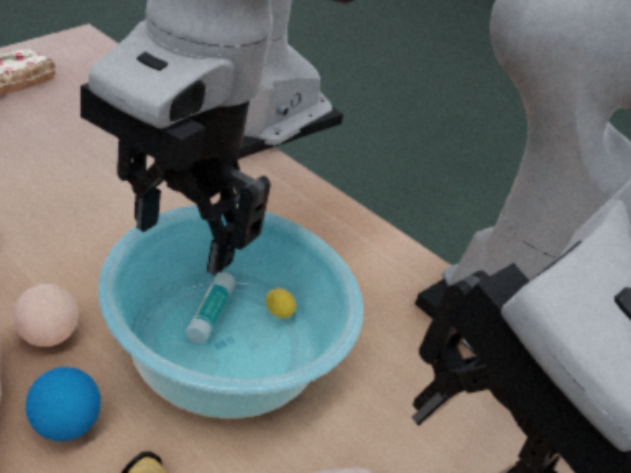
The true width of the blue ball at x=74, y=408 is 5.9 cm.
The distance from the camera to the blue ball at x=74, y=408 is 58.0 cm.
